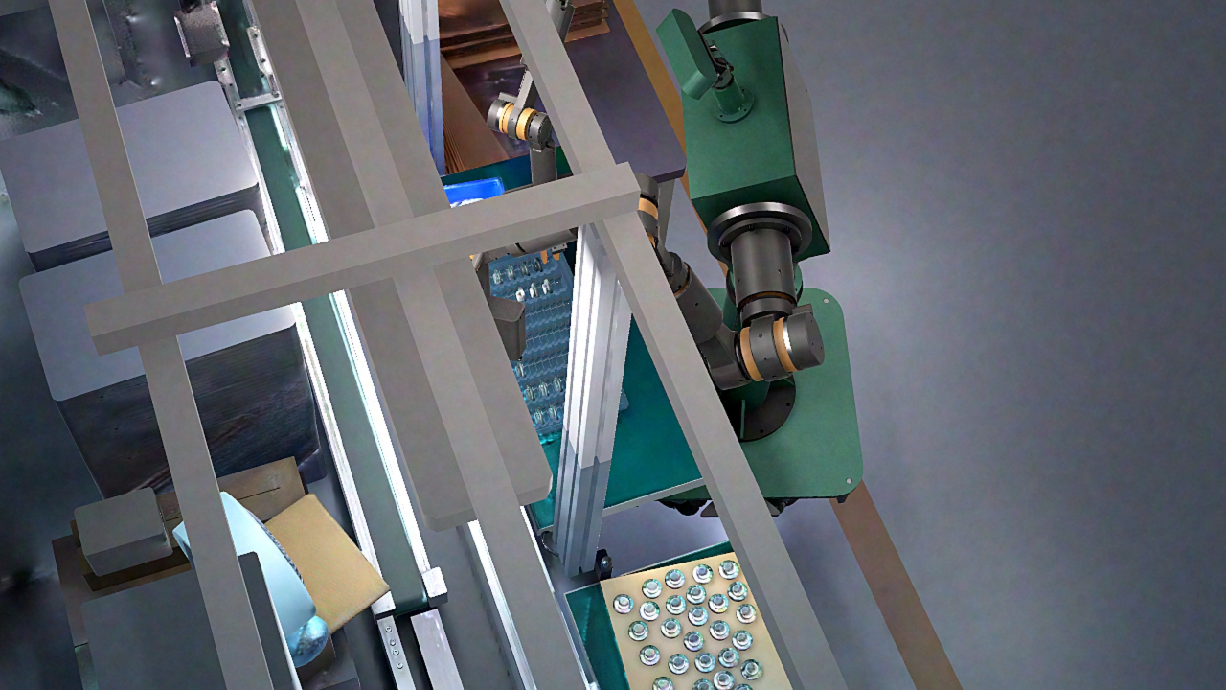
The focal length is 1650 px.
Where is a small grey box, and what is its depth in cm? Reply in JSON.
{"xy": [141, 523], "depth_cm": 250.6}
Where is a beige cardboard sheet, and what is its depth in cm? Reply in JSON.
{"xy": [765, 648], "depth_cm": 263.2}
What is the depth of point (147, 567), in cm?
261.0
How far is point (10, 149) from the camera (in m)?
2.554
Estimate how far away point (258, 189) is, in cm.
256.5
